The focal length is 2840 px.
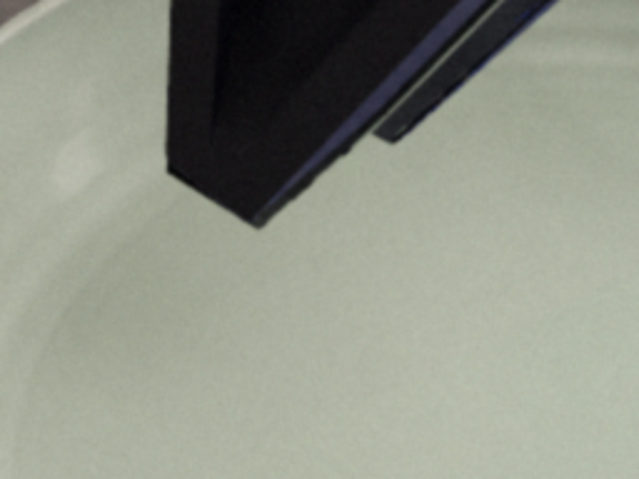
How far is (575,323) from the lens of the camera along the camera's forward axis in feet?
1.289

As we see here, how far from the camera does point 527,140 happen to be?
424 mm

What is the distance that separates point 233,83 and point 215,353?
0.493 feet

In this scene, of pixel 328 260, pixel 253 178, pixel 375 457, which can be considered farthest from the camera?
pixel 328 260

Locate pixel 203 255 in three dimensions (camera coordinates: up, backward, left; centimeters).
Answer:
(-0.2, -40.9, 1.7)

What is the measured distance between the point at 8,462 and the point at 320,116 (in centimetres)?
15.1

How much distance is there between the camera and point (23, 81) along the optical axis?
416 millimetres

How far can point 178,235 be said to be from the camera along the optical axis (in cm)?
41.3

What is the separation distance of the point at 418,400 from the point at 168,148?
137 millimetres

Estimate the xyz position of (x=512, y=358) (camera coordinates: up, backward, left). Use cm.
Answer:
(-1.6, -38.9, -2.7)

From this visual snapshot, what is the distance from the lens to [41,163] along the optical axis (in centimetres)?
41.6

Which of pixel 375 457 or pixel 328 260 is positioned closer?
pixel 375 457

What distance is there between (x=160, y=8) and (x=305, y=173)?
184 millimetres

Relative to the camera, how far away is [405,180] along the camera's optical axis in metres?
0.419

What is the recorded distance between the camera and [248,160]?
0.812ft

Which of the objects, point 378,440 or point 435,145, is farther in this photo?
point 435,145

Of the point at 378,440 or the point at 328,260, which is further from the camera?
the point at 328,260

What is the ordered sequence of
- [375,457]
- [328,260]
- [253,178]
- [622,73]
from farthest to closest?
[622,73]
[328,260]
[375,457]
[253,178]

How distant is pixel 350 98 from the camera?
23.7 cm

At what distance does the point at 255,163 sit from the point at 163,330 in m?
0.153

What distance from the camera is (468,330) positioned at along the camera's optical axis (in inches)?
15.49

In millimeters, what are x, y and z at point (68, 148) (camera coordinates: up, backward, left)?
(13, -419, 37)
